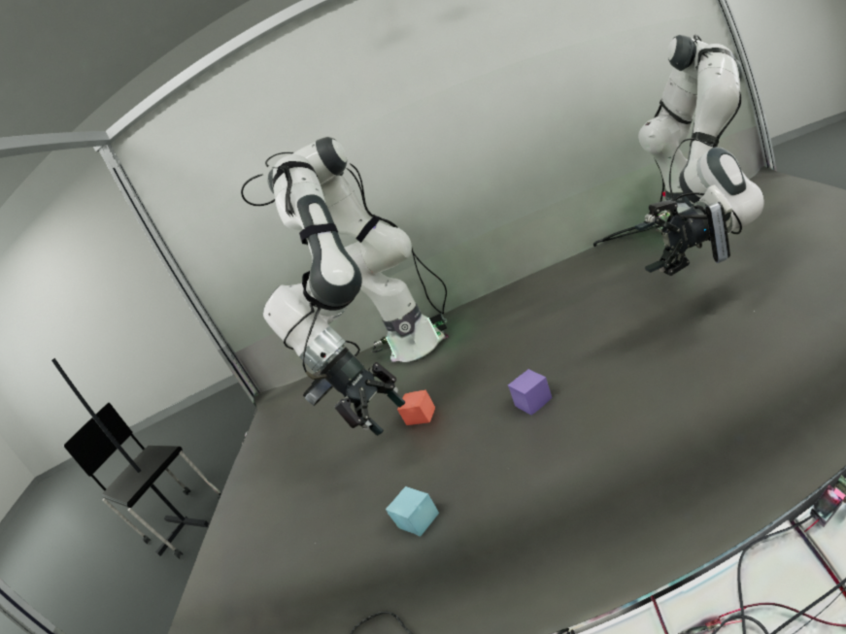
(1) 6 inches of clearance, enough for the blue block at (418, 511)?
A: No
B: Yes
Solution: B
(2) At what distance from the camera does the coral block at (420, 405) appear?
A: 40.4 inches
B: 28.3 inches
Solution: A
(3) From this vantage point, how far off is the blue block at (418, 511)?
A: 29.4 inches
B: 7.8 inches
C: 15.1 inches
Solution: A
